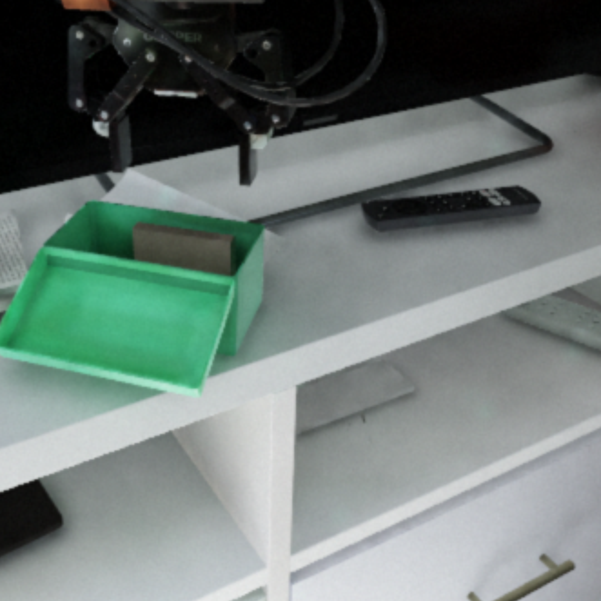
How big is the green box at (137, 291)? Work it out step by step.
True size: about 15.7 cm
Edges: (29, 268), (253, 316)
Size in pixels = sqrt((253 - 29)^2 + (316 - 268)^2) = 229 px
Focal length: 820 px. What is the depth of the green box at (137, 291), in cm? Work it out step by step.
Depth = focal length * true size / size in pixels = 820 * 15.7 / 229 = 56.2 cm
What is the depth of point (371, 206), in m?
0.71
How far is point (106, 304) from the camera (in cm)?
53.7
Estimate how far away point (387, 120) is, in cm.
95.3
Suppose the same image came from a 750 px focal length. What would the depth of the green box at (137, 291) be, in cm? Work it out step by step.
Depth = focal length * true size / size in pixels = 750 * 15.7 / 229 = 51.4 cm
